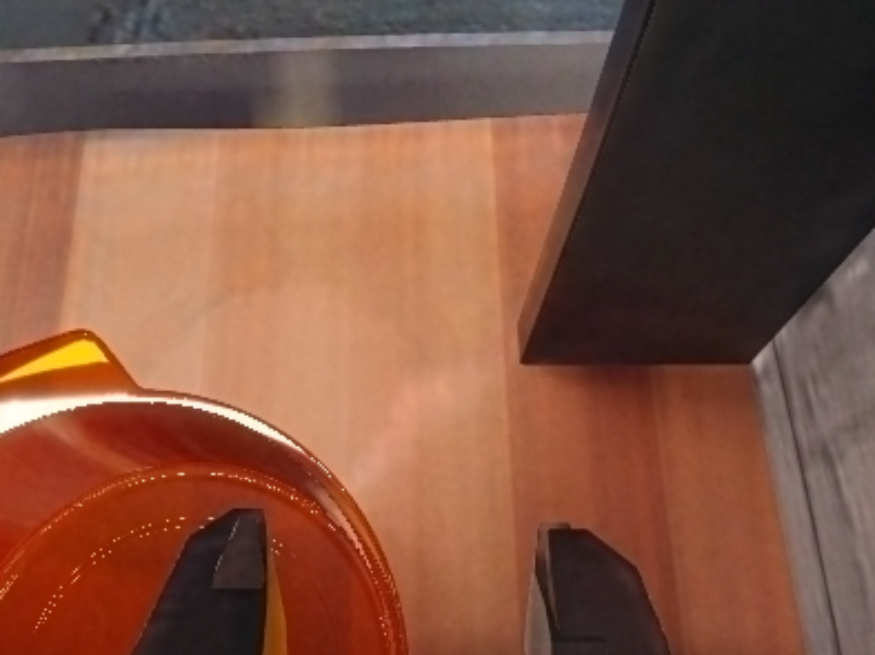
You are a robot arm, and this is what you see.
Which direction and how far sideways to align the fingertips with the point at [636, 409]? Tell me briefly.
4.2 centimeters to the right, roughly.
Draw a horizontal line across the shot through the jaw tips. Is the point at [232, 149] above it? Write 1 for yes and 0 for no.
1.
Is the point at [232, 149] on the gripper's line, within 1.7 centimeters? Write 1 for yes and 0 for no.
0
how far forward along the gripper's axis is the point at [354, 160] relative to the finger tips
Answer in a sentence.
I'd say 9.8 centimeters.
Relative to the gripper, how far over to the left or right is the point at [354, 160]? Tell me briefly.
Maybe 1.4 centimeters to the left.
